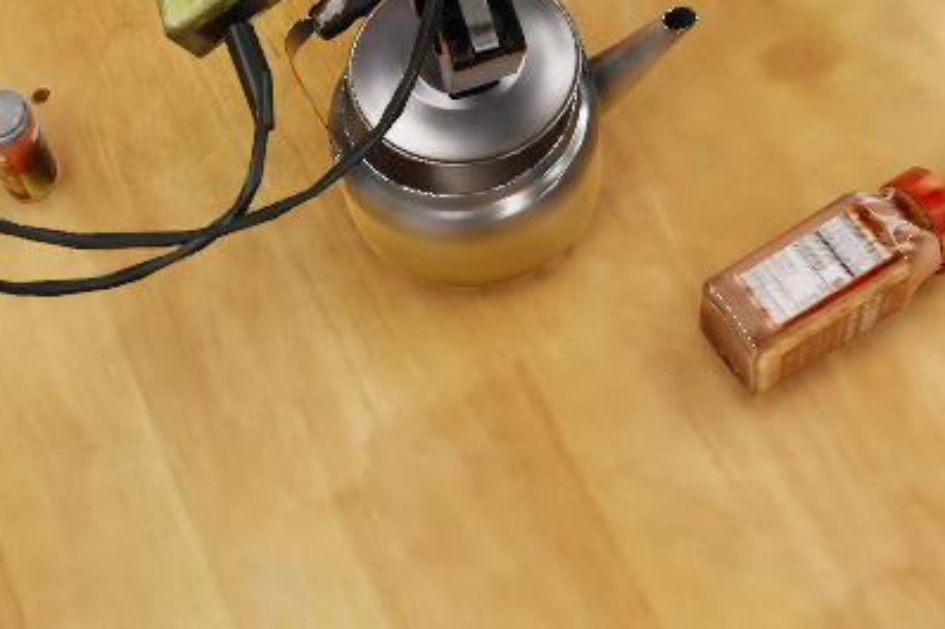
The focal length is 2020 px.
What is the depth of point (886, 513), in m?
0.790
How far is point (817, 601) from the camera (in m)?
0.777
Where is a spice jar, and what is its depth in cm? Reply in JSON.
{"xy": [839, 245], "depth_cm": 80.0}
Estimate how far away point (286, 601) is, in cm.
80.6
